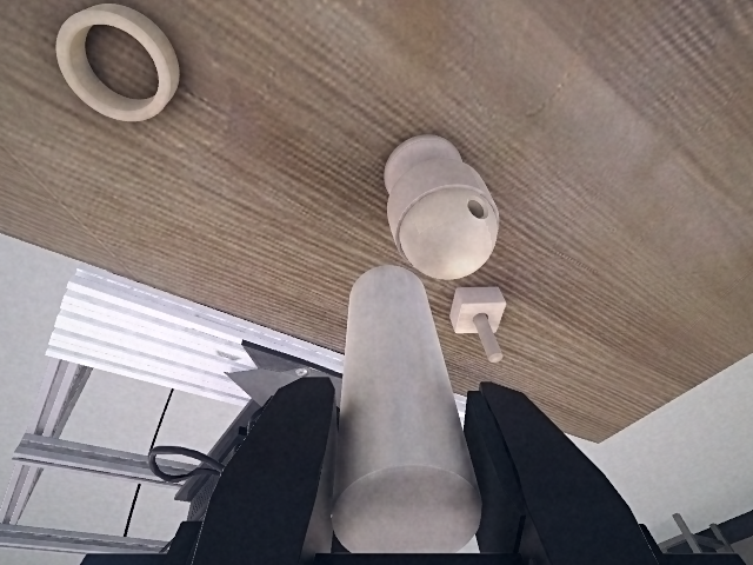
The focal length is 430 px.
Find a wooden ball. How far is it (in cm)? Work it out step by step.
Position in the image: (452, 234)
Edges: (415, 268), (484, 199)
Apparent size = sqrt((484 - 415)^2 + (268 - 199)^2) = 98 px
Actual size: about 4.0 cm
Distance = focal length * actual size / apparent size = 430 * 4.0 / 98 = 17.6 cm
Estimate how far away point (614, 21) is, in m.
0.195
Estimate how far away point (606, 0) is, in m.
0.189
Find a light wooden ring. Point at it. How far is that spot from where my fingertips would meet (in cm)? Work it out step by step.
Where the fingertips would meet: pixel (400, 413), depth: about 10.3 cm
Light wooden ring: pixel (152, 39), depth: about 16.8 cm
Ahead = object depth - fingertip depth = 16.8 - 10.3 = 6.5 cm
Right of the fingertips: about -9.3 cm
Down from the fingertips: about -12.6 cm
Distance = sqrt(ahead^2 + right^2 + down^2) = sqrt(6.5^2 + (-9.3)^2 + (-12.6)^2) = 17.0 cm
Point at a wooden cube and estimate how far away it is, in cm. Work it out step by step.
Position in the image: (462, 320)
Edges: (450, 309), (504, 309)
Apparent size = 504 - 450 = 54 px
Actual size: about 3.6 cm
Distance = focal length * actual size / apparent size = 430 * 3.6 / 54 = 28.7 cm
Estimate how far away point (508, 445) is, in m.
0.077
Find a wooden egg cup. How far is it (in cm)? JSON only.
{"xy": [428, 165], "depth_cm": 18.8}
